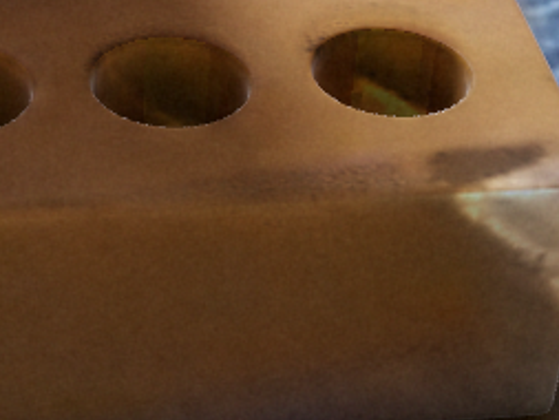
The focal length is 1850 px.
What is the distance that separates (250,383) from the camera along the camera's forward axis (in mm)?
235

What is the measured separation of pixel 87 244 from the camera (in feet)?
0.712

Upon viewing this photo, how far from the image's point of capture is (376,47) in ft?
0.827

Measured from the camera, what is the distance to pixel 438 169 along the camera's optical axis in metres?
0.225

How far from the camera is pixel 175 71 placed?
248 mm

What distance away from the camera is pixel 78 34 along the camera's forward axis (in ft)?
0.800

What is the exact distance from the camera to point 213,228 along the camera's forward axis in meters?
0.219

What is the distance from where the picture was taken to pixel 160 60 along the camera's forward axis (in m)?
0.247

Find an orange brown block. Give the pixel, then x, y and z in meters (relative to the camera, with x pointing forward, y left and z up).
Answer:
(14, 193), at (0.216, 0.031, 0.002)
